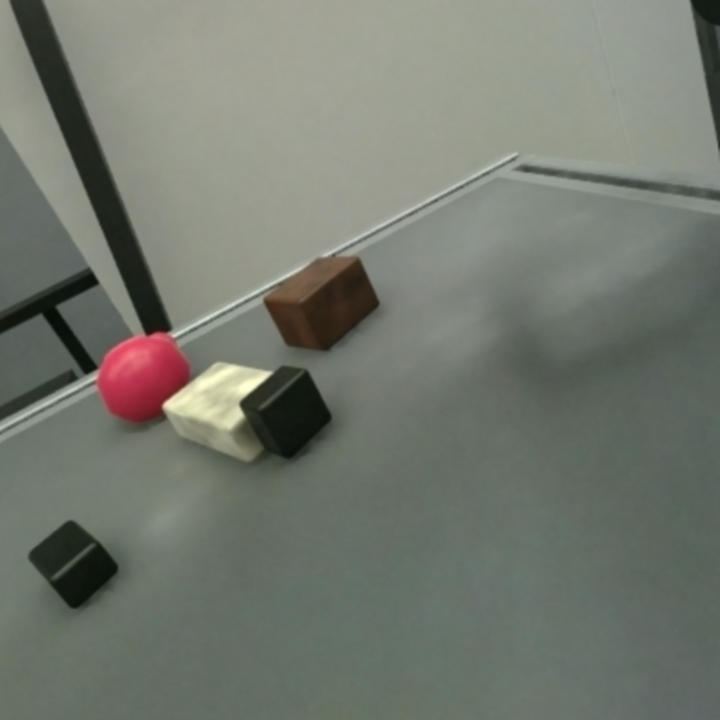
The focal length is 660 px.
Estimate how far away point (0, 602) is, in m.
0.281
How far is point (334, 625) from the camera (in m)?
0.199
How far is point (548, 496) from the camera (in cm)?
21.0
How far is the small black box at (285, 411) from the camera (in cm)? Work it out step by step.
True size ~ 3.4 cm
Edges: (256, 436), (316, 386)
Size in the image = sqrt((316 - 256)**2 + (436 - 386)**2) = 78 px
Distance from the camera = focal length * true size / size in the image = 660 * 3.4 / 78 = 28.8 cm
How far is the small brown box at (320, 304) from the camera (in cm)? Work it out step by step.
True size ~ 6.2 cm
Edges: (280, 334), (365, 272)
Size in the image = sqrt((365 - 280)**2 + (334 - 272)**2) = 105 px
Distance from the camera = focal length * true size / size in the image = 660 * 6.2 / 105 = 39.0 cm
